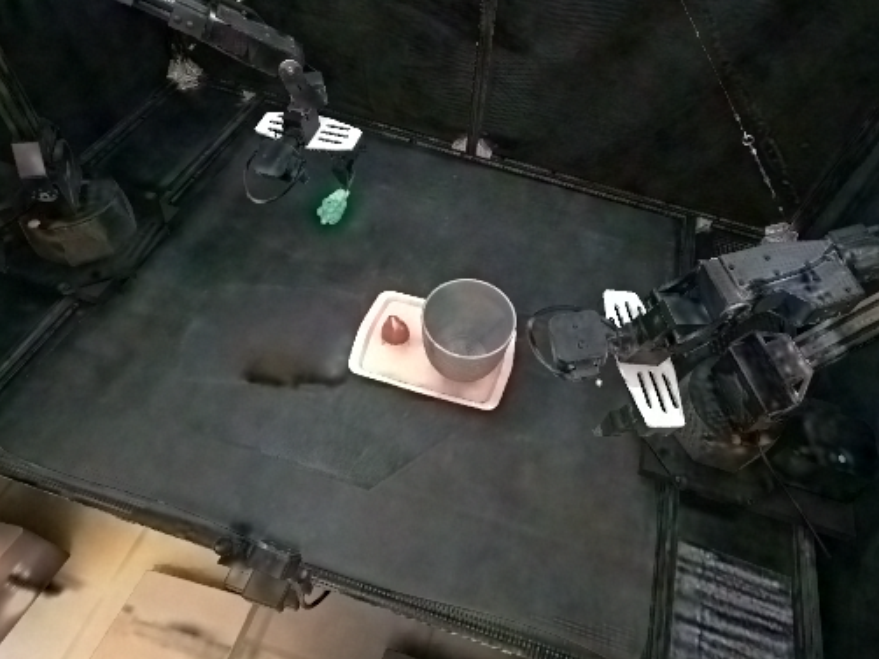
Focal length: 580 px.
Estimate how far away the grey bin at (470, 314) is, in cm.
77.5
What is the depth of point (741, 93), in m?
0.912
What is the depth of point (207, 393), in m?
0.765
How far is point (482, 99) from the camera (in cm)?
100.2
